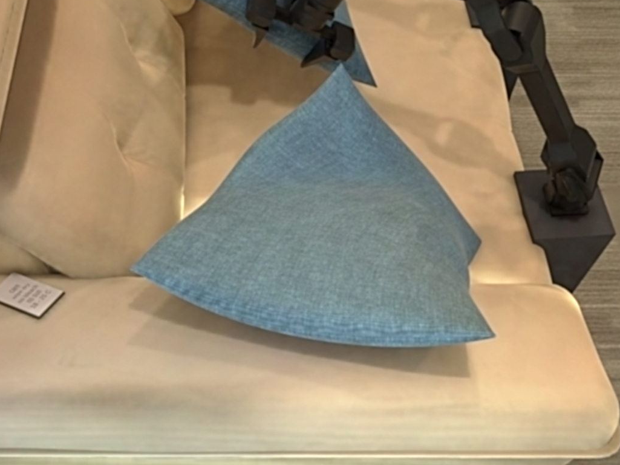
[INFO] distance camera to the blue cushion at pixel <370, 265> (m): 0.934
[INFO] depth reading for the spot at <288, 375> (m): 0.945
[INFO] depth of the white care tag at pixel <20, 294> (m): 1.012
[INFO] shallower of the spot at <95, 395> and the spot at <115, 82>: spot at <95, 395>
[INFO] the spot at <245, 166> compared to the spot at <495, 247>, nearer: spot at <245, 166>
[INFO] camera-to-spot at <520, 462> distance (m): 1.081
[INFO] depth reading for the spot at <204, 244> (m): 0.933
